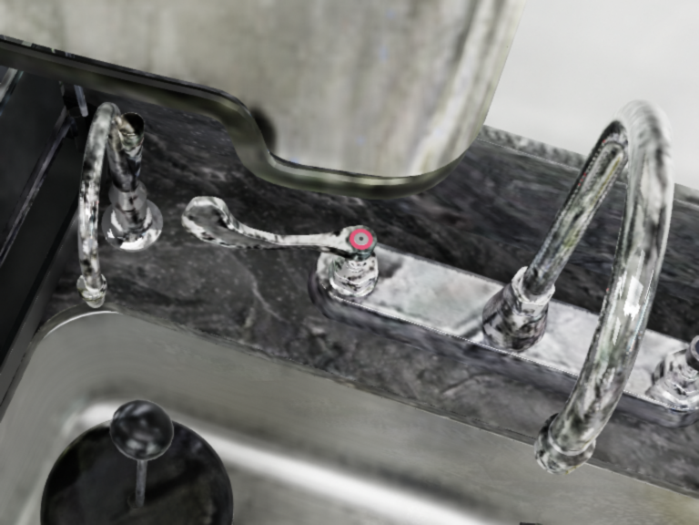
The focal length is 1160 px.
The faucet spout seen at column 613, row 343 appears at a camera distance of 410 millimetres.
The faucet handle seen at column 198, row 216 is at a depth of 618 millimetres.
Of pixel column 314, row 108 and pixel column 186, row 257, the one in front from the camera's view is pixel column 314, row 108.
